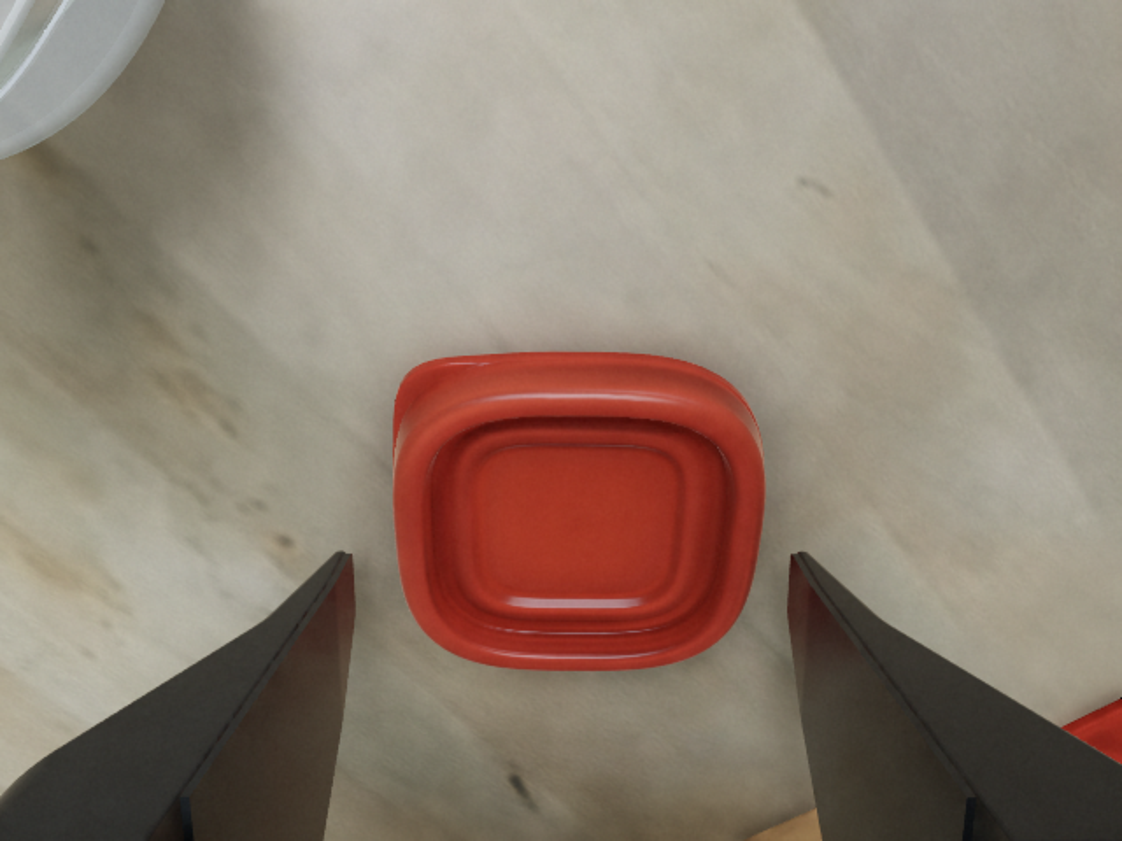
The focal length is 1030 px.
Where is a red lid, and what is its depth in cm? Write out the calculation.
Pixel: (547, 494)
Edge pixels: (392, 511), (763, 511)
Size in pixels = 763 − 392 = 371 px
True size ≈ 6.5 cm
Depth = focal length × true size ÷ size in pixels = 1030 × 6.5 ÷ 371 = 18.0 cm
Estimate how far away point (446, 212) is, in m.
0.161
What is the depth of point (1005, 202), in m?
0.160
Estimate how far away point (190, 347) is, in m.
0.175
